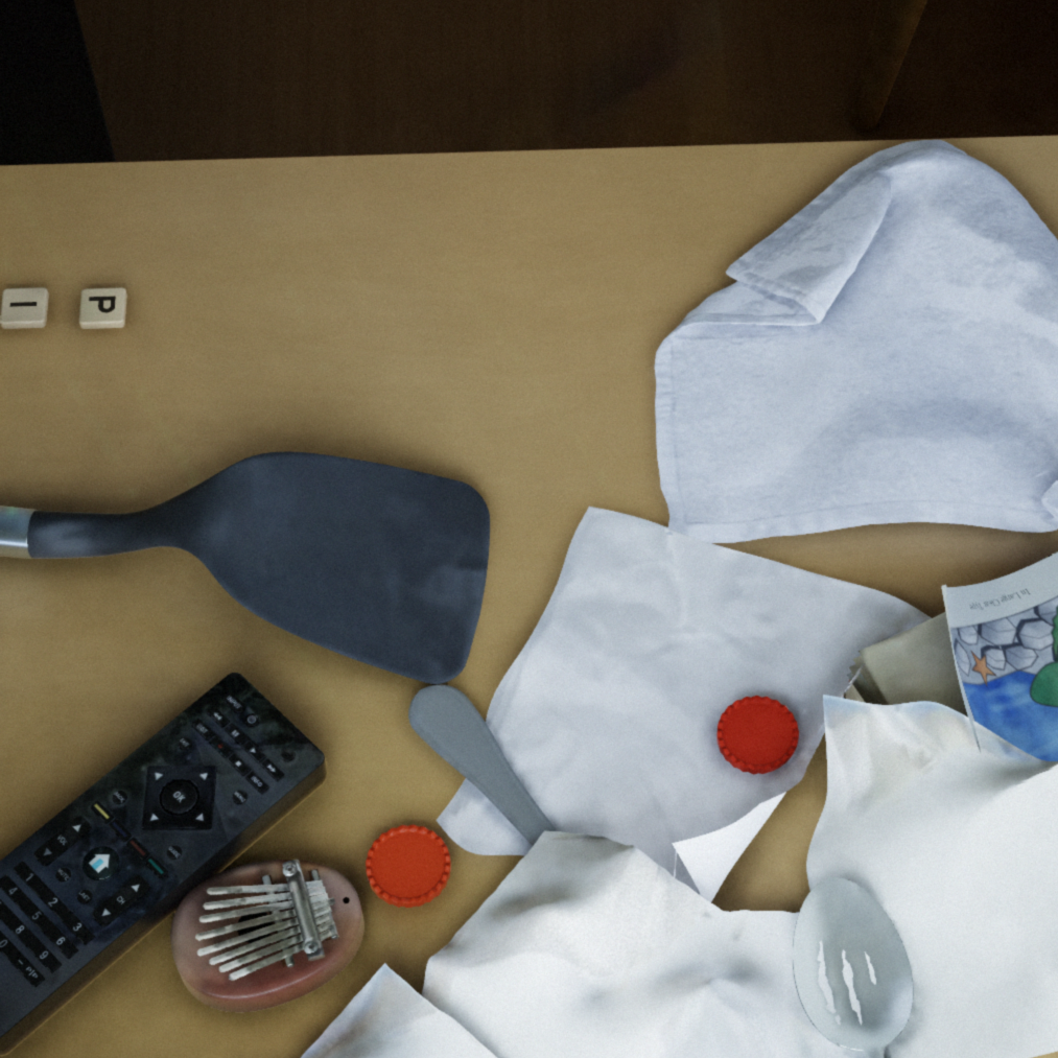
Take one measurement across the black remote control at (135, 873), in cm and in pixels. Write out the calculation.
Real span ≈ 5.6 cm
Opposite edges: (73, 801), (170, 914)
Apparent span = √((170 − 73)² + (914 − 801)²) = 149 px
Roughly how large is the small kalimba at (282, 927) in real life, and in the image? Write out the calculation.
Real span ≈ 6.9 cm
Opposite edges: (175, 963), (360, 901)
Apparent span = √((360 − 175)² + (963 − 901)²) = 195 px
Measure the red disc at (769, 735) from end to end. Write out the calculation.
Real span ≈ 3.2 cm
Opposite edges: (716, 735), (798, 735)
Apparent span = 798 − 716 = 82 px
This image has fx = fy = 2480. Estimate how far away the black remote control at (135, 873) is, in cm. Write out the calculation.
Distance from the camera = focal length × real span ÷ apparent span = 2480 × 5.6 ÷ 149 = 93.2 cm
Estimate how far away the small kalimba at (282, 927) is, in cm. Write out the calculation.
Distance from the camera = focal length × real span ÷ apparent span = 2480 × 6.9 ÷ 195 = 87.8 cm
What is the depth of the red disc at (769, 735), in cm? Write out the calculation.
Distance from the camera = focal length × real span ÷ apparent span = 2480 × 3.2 ÷ 82 = 96.8 cm
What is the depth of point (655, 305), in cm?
107.5
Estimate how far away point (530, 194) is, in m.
1.105
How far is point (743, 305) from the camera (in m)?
1.068
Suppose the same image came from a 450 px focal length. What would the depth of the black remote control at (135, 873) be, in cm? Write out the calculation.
Distance from the camera = focal length × real span ÷ apparent span = 450 × 5.6 ÷ 149 = 16.9 cm
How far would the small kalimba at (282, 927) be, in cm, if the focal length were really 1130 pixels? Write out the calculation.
Distance from the camera = focal length × real span ÷ apparent span = 1130 × 6.9 ÷ 195 = 40.0 cm
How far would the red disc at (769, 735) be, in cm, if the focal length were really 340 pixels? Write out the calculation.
Distance from the camera = focal length × real span ÷ apparent span = 340 × 3.2 ÷ 82 = 13.3 cm
